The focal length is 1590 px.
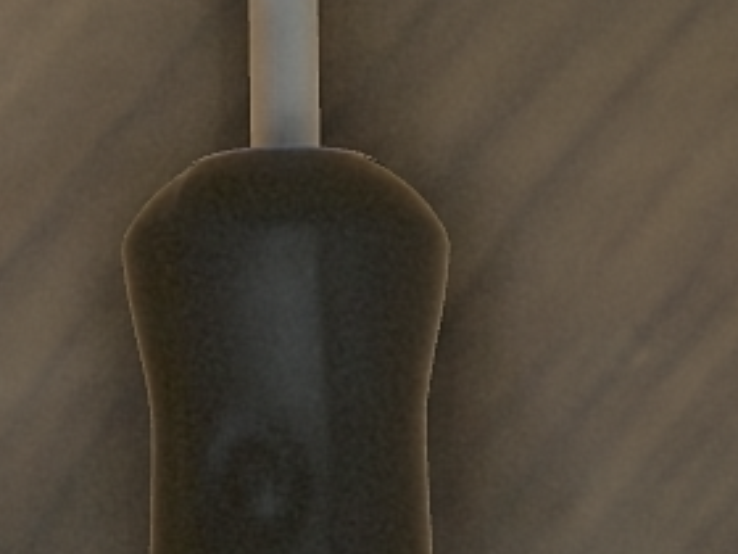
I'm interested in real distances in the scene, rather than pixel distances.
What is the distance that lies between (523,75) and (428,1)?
1.2 cm

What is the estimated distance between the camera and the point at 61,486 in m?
0.15

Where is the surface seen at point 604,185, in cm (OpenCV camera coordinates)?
(2.3, -0.9, 15.2)

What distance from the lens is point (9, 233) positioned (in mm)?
150

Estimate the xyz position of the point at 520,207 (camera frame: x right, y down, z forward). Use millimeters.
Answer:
(14, -7, 152)

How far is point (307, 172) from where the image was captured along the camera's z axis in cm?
12.5

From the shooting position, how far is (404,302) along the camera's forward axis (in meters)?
0.13

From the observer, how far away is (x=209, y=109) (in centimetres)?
15.2

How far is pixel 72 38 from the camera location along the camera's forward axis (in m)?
0.15

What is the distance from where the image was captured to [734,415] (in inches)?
5.93

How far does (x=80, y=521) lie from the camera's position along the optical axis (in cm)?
14.8

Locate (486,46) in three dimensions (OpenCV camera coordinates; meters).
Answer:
(0.011, -0.022, 0.153)

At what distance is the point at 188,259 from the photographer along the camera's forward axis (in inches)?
4.88
